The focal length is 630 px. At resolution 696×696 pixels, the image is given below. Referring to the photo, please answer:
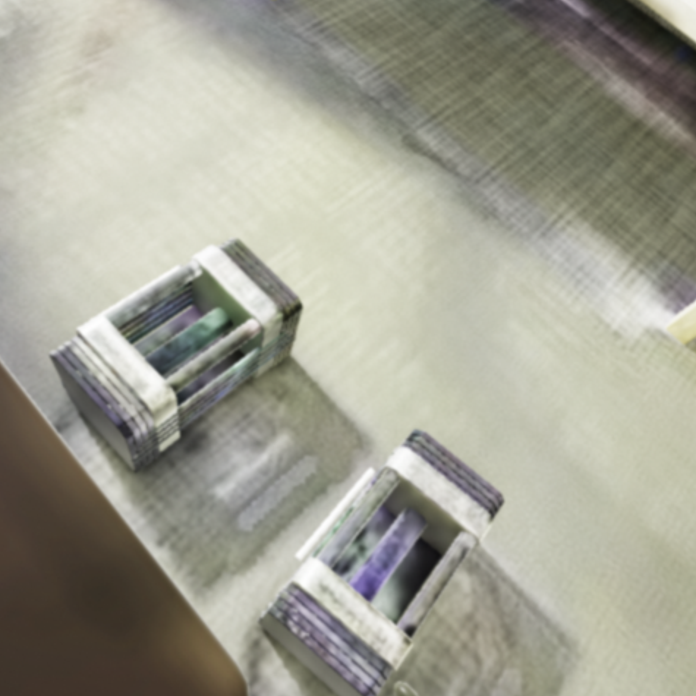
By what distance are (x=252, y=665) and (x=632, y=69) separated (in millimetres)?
1482

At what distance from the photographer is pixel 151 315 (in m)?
0.844

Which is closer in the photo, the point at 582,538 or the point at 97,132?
the point at 582,538

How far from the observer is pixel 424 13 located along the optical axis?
4.655ft

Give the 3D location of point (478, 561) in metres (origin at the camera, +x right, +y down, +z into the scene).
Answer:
(0.181, 0.298, 0.869)

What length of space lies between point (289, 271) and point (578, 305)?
0.514m

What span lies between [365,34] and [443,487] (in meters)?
1.027

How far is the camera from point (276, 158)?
1.134 m

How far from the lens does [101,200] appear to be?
3.339 ft

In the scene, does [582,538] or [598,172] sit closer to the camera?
[582,538]

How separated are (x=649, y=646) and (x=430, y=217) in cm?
75.8

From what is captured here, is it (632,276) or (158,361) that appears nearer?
(158,361)

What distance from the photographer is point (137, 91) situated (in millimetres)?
1140

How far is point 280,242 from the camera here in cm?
105.2

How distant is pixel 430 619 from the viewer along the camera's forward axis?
820 millimetres

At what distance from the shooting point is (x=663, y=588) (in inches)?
35.72

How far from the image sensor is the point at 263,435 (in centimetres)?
89.0

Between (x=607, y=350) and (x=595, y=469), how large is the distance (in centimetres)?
22.4

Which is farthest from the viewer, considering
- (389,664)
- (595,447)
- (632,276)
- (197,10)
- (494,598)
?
(197,10)

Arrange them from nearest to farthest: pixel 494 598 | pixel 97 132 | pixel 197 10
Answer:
1. pixel 494 598
2. pixel 97 132
3. pixel 197 10

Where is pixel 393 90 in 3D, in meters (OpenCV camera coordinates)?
(0.091, -0.517, 1.282)

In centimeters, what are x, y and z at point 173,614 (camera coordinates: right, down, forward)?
(-11.3, 17.2, 40.1)

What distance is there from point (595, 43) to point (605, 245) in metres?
0.606
